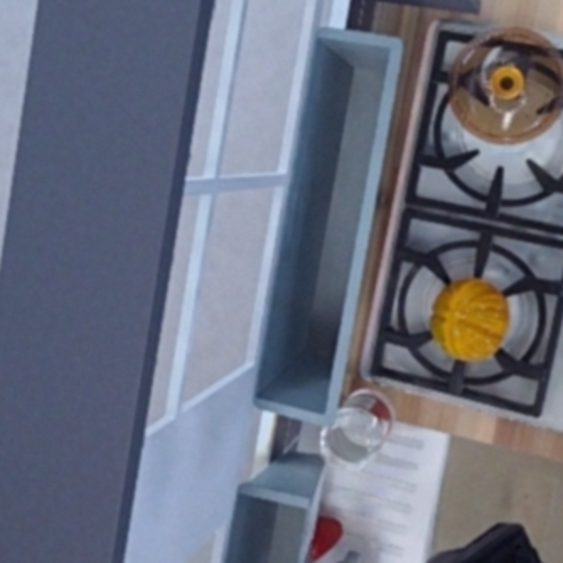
how wide would u say the orange pumpkin is
(Unit: mm) Number only. -> 58
Work out how far the orange pumpkin is from the camera's viewpoint. (Unit: mm) Number only. -> 740
